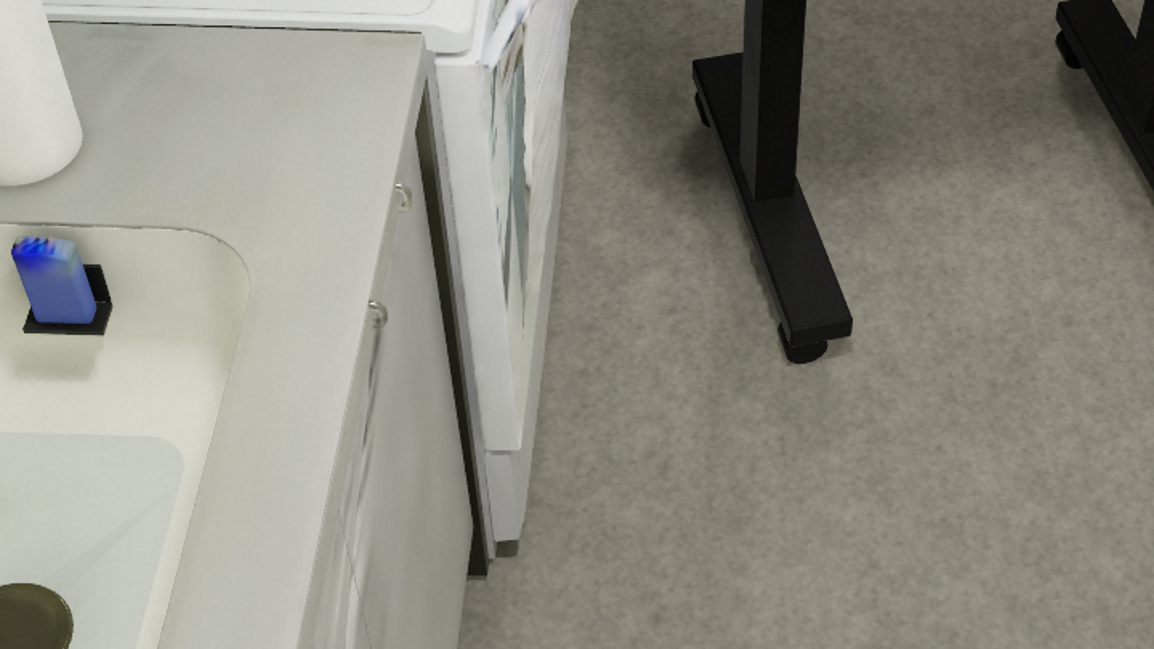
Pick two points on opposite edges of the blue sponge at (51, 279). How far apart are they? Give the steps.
True size ≈ 5.4 cm
Endpoints: (24, 289), (84, 269)
Size in the image = sqrt((84 - 24)^2 + (289 - 269)^2) = 63 px
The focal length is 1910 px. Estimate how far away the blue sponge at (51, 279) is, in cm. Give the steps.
Depth = focal length * true size / size in the image = 1910 * 5.4 / 63 = 163.7 cm
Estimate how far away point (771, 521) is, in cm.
251.7
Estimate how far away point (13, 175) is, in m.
1.620
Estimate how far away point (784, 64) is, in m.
2.579
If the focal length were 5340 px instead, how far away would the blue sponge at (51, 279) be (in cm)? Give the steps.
Depth = focal length * true size / size in the image = 5340 * 5.4 / 63 = 457.7 cm
